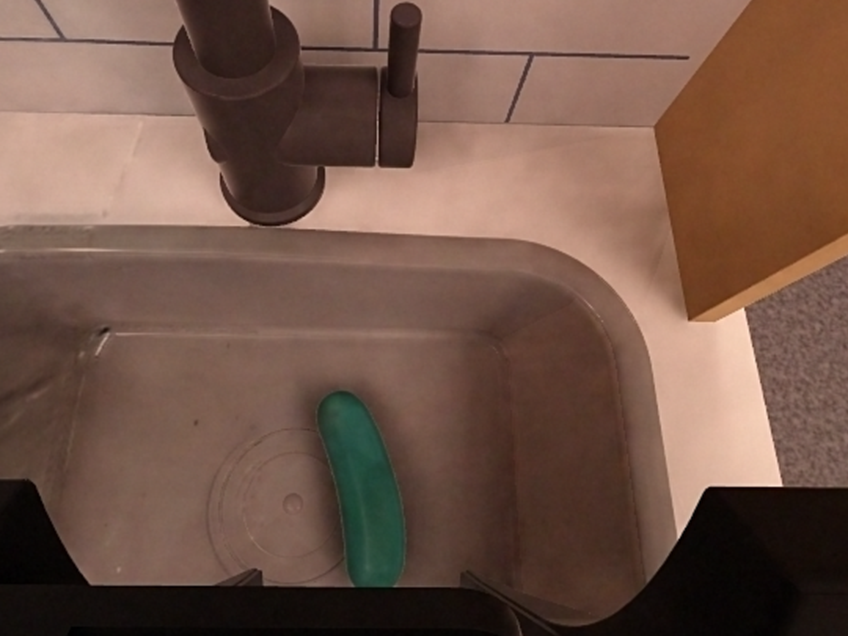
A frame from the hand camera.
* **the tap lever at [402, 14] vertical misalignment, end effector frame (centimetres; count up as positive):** 13.4
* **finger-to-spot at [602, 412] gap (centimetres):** 9.1
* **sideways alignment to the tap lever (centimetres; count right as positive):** 1.0
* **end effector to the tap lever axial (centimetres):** 3.9
